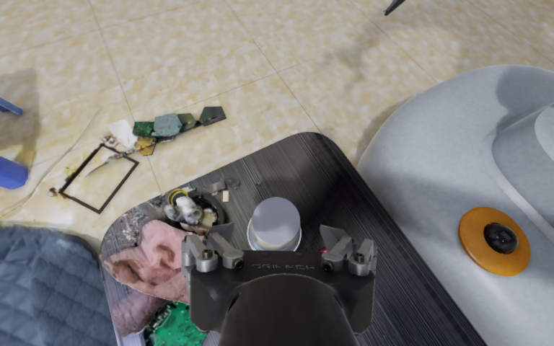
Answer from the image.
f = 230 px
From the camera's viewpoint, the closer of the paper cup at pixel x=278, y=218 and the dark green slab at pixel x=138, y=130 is the paper cup.
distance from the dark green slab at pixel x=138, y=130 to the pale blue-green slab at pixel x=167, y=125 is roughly 0.088 m
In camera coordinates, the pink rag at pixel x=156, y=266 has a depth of 0.271 m.
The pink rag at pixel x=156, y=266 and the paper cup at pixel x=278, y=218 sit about 0.160 m from each other.
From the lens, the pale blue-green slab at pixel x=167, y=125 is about 0.692 m away.
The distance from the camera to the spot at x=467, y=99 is 0.432 m.
